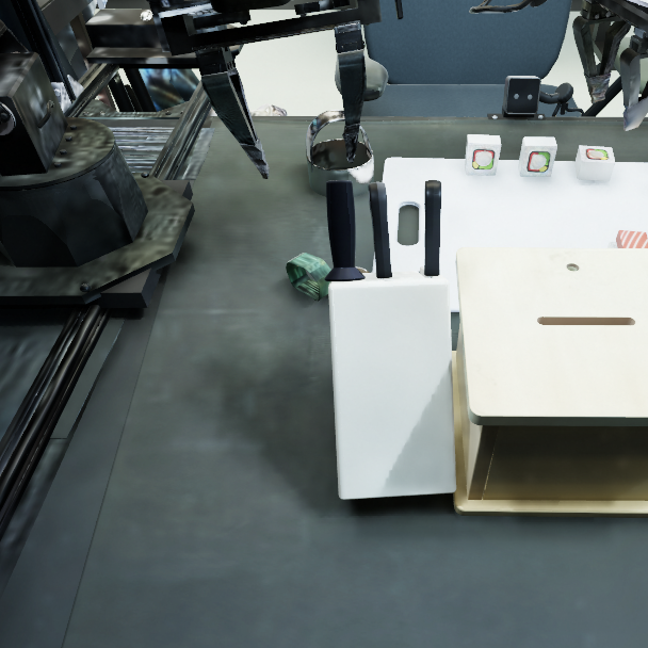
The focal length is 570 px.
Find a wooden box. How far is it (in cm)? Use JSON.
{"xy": [611, 385], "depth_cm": 31.6}
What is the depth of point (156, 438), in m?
0.424
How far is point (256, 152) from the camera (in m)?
0.449
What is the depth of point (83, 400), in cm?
44.7
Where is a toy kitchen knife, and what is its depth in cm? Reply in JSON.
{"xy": [375, 208], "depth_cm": 32.8}
